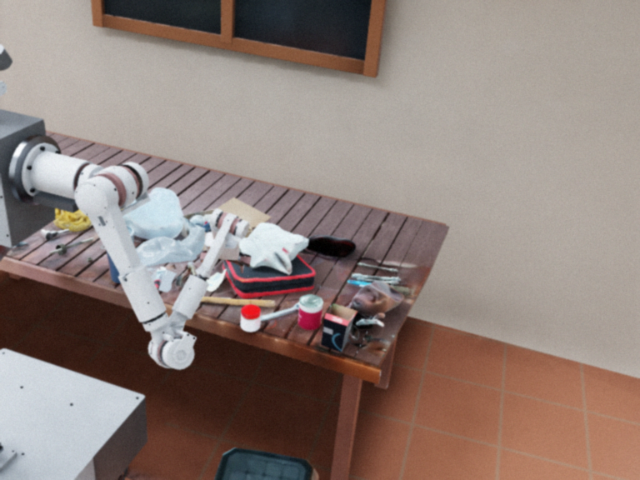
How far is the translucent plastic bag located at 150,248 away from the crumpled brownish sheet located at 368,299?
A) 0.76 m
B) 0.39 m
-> A)
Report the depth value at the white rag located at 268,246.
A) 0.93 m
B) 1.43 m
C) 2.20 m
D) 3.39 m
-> C)
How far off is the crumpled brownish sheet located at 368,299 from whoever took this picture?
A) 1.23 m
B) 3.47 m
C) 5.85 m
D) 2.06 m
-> D)
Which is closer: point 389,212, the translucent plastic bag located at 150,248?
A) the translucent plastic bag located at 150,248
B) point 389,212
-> A)
